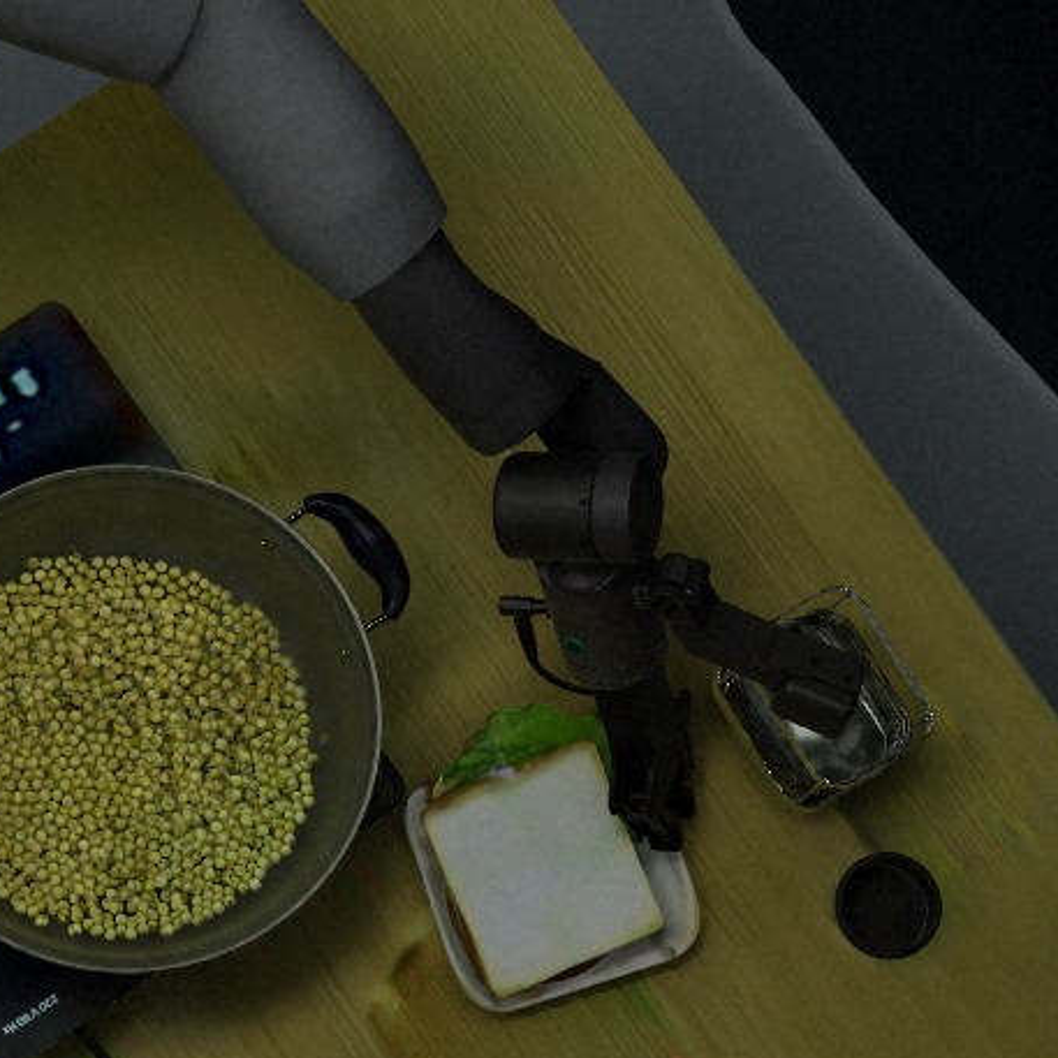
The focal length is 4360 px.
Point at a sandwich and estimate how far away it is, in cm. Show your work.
Pixel: (498, 867)
Endpoints: (491, 713), (576, 976)
Apparent size = sqrt((576 - 491)^2 + (976 - 713)^2) = 276 px
Actual size ≈ 15.6 cm
Depth = focal length * actual size / apparent size = 4360 * 15.6 / 276 = 246.4 cm
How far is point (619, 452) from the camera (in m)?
2.307
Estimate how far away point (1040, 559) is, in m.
3.315
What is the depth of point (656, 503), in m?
2.290
